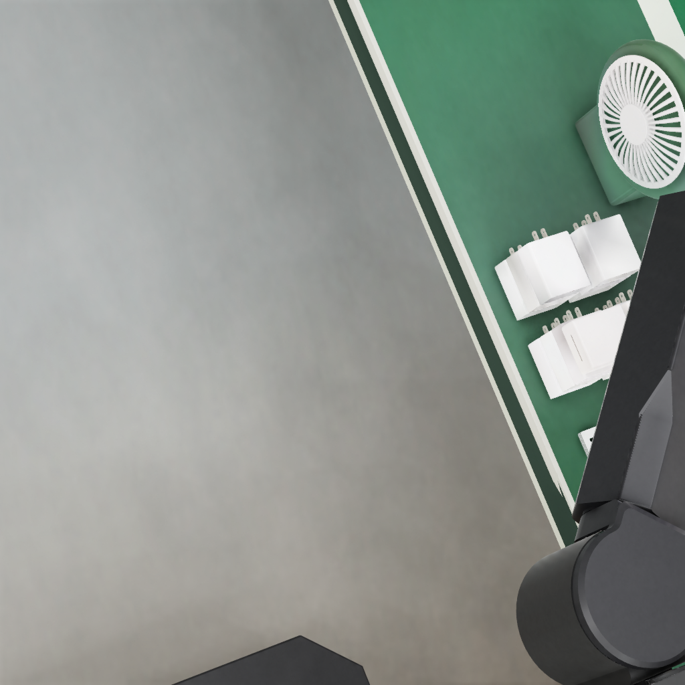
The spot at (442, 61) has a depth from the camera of 2.45 m.
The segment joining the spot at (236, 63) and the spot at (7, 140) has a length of 0.37 m.
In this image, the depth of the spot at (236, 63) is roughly 3.22 m.
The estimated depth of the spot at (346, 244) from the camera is 3.20 m.
